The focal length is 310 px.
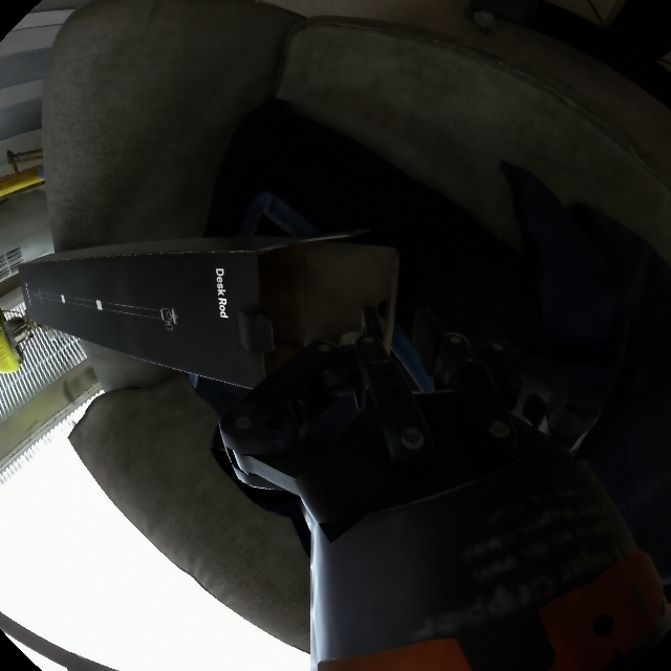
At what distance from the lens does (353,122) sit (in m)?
0.27

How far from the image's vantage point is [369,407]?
3.74 inches

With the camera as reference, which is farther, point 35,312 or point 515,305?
point 35,312

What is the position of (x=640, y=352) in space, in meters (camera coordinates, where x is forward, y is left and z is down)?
(0.181, -0.278, 0.016)

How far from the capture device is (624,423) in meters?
0.17

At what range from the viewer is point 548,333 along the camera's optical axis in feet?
0.62

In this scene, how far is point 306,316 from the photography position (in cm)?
23.0

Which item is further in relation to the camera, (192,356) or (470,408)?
(192,356)

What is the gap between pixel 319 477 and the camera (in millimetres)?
70

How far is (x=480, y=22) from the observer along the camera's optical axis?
33.2cm

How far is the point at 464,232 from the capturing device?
0.23 meters

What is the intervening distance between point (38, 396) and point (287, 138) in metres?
1.15

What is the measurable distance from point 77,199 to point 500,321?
1.528 feet

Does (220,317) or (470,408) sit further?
(220,317)

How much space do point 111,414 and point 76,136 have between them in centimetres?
44.7

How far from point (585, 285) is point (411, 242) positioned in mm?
136

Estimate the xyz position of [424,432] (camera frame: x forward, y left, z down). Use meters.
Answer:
(0.074, -0.023, 0.025)

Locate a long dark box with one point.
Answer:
(194, 328)
